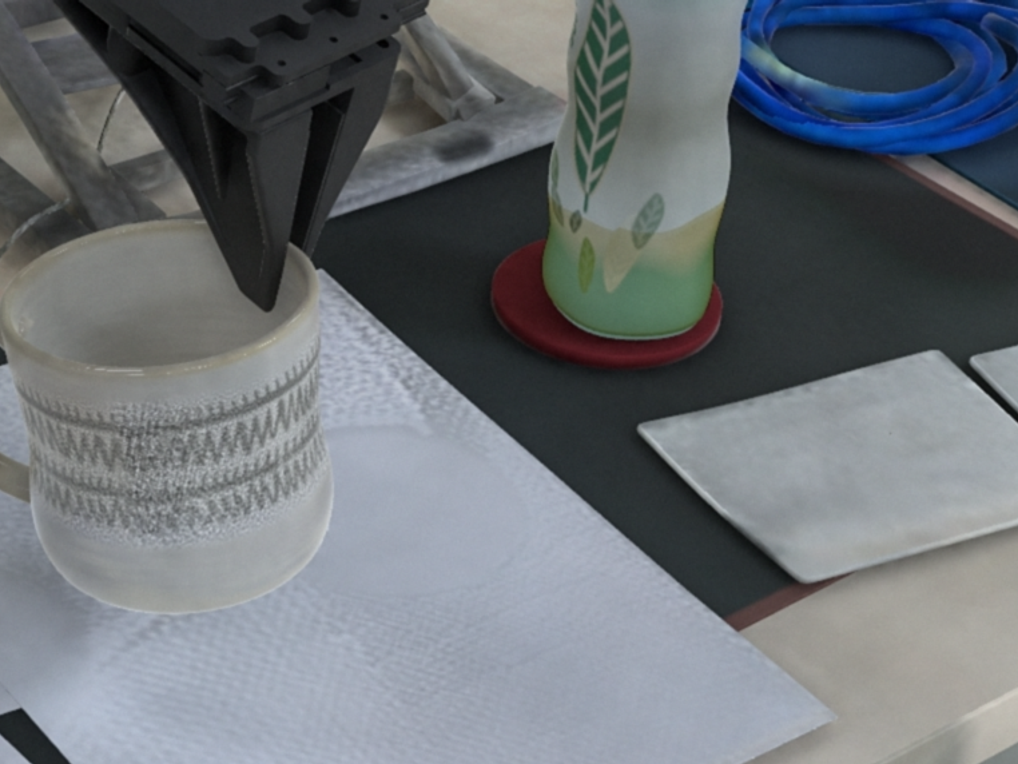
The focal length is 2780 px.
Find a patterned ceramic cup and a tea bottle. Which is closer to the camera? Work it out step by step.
Patterned ceramic cup: at (154, 371), depth ≈ 74.5 cm
Tea bottle: at (656, 198), depth ≈ 96.5 cm
Comparison: 74.5 < 96.5
Answer: patterned ceramic cup
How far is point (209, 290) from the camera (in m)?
0.826
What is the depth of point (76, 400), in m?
0.755
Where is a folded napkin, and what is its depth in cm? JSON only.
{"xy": [875, 476], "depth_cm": 95.4}
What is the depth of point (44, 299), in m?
0.805
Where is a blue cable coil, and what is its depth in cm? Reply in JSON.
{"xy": [902, 116], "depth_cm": 116.6}
